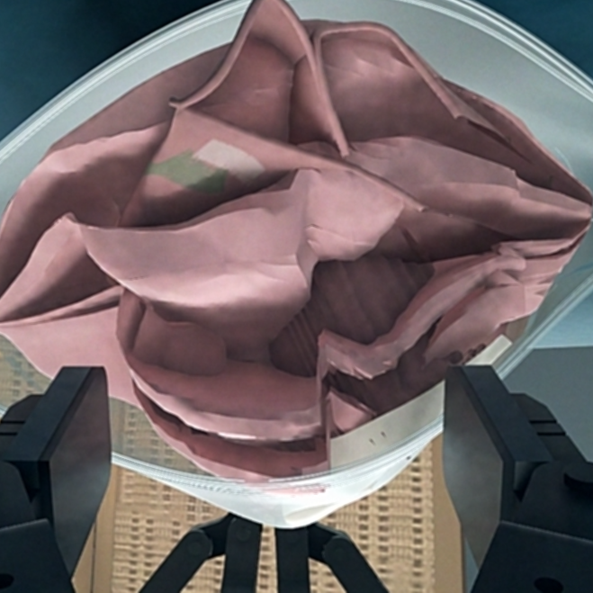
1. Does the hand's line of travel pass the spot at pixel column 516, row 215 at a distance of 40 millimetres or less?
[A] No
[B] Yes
[A]
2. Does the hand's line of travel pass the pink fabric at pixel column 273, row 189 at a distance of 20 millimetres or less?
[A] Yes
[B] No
[B]
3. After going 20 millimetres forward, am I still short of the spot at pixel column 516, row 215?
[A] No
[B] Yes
[B]
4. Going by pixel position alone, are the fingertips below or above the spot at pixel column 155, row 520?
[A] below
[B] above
[B]
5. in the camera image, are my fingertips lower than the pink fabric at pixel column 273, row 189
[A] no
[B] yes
[B]
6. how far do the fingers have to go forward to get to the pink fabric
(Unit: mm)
12 millimetres.
